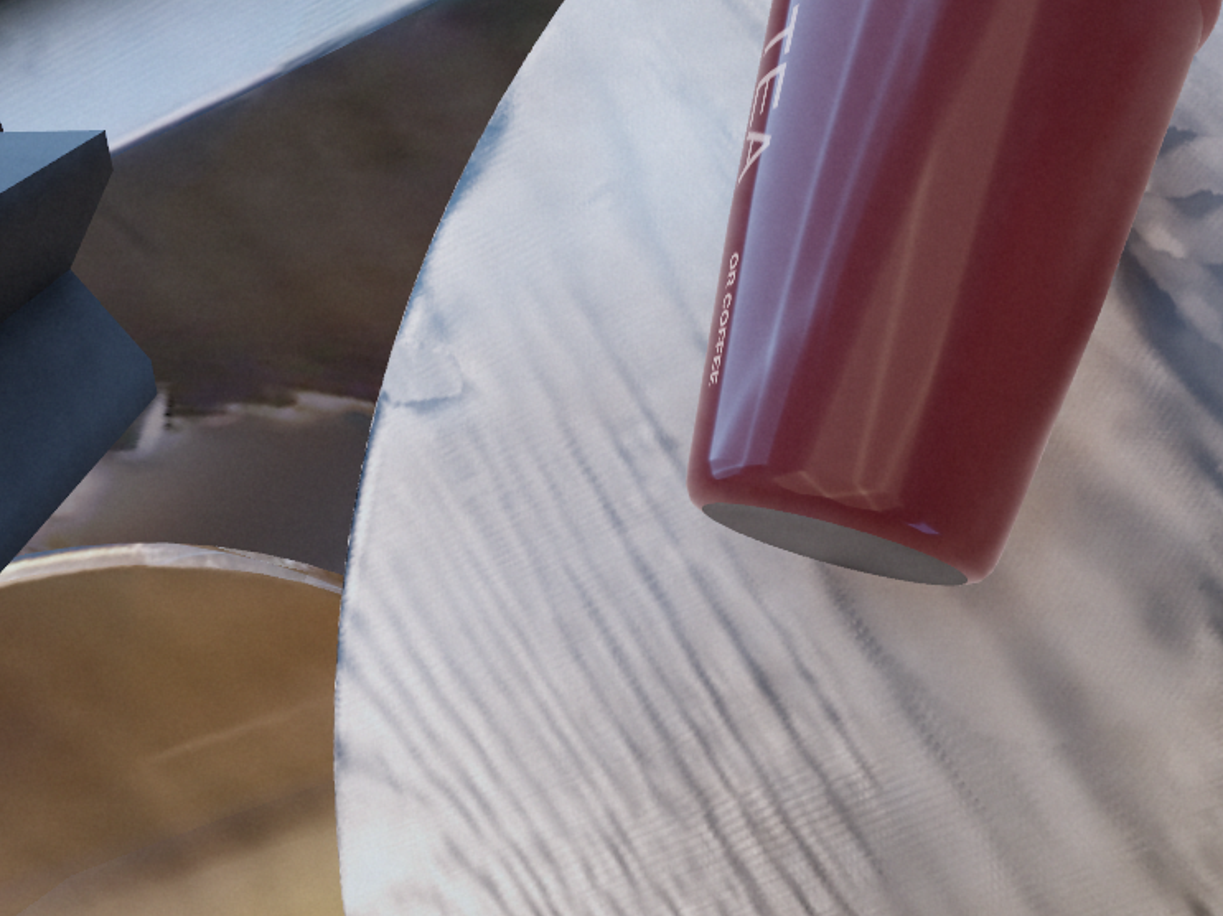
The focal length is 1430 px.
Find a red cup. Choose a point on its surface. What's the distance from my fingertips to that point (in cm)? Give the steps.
Where the fingertips would meet: at (708, 198), depth ≈ 11.3 cm
Red cup: at (960, 88), depth ≈ 24.4 cm
Ahead = object depth − fingertip depth = 24.4 − 11.3 = 13.1 cm
Right of the fingertips ≈ 5.0 cm
Down from the fingertips ≈ -4.9 cm
Straight-line distance = √(ahead² + right² + down²) = √(13.1² + 5.0² + (-4.9)²) = 14.9 cm
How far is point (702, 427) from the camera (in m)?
0.266
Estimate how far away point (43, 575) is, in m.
0.522
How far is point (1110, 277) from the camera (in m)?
0.266
